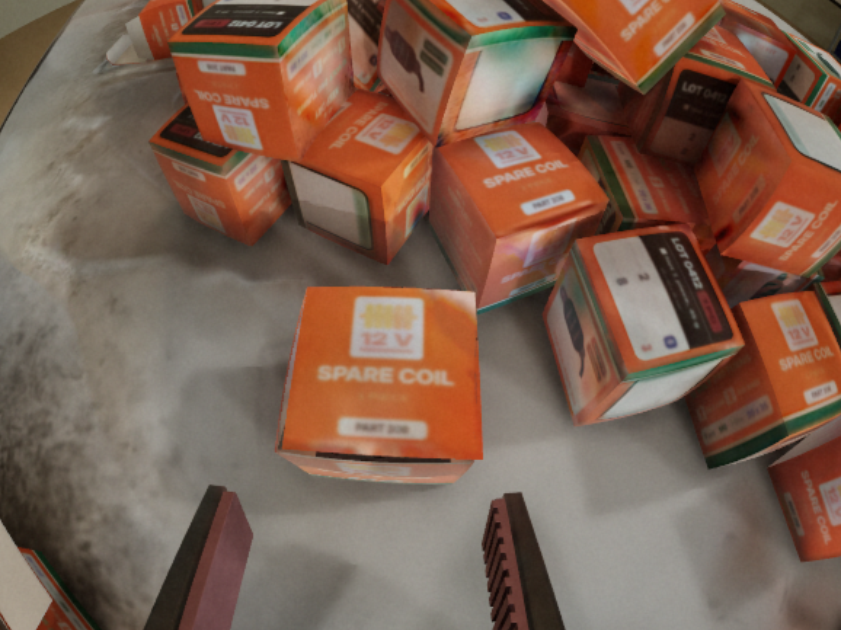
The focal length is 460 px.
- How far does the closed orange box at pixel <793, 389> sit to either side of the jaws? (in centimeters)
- Right 14 centimeters
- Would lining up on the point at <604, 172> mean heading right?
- Yes
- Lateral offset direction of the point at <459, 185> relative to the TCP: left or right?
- Right
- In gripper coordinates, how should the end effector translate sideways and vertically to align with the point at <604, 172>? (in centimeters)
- Right 9 centimeters, up 6 centimeters
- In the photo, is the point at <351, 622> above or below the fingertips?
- Below
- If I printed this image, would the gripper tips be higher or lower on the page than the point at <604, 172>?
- Lower
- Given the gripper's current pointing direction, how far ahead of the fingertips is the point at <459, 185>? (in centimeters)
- 9 centimeters
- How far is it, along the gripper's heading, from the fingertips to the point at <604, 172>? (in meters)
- 0.09 meters
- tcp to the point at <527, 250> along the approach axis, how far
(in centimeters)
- 7 centimeters
